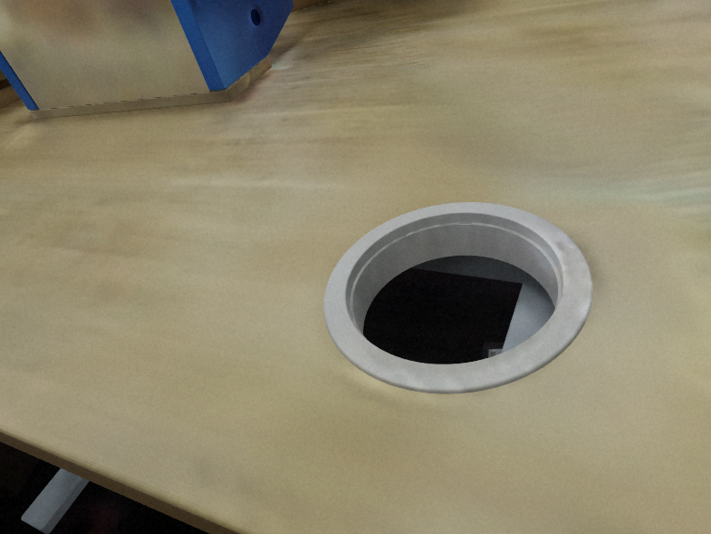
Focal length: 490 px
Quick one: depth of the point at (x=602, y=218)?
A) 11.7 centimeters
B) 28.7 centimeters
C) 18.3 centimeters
C)
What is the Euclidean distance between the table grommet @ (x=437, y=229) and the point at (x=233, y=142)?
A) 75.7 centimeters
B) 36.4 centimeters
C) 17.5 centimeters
C)
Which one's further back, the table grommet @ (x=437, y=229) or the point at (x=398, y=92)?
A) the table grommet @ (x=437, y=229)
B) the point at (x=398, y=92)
B)
